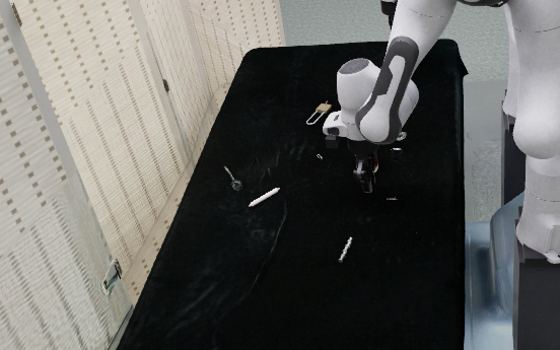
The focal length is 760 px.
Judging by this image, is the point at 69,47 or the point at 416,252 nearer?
the point at 416,252

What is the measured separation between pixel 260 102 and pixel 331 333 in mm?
956

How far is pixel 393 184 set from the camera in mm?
1940

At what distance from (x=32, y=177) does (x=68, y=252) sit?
0.204m

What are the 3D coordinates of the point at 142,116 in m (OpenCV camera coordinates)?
(-0.412, -0.176, 2.283)

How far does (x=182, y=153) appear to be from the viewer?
244.3 cm

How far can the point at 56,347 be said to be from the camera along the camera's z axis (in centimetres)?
166.4

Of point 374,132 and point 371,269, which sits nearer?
point 374,132

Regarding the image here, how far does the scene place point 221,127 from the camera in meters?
2.279

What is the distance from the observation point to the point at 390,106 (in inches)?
60.84

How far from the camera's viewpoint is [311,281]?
5.648 ft

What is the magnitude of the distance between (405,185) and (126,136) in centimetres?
85.5

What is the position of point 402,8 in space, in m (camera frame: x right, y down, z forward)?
(0.237, -0.322, 1.469)

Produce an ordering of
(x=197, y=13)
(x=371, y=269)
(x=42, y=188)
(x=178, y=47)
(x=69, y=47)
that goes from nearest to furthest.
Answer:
(x=42, y=188)
(x=371, y=269)
(x=69, y=47)
(x=178, y=47)
(x=197, y=13)

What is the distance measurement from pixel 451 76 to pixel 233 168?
0.726 metres

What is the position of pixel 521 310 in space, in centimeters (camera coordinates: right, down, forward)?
(55.9, 31.4, 175.5)

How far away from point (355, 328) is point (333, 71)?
105.9 cm

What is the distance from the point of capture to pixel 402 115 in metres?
1.593

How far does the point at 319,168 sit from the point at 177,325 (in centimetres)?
59.8

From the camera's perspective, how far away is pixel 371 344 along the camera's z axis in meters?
1.554

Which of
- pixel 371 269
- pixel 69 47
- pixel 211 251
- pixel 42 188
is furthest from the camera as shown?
pixel 69 47

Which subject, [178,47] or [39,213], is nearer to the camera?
[39,213]

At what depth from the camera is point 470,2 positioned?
4.355 ft
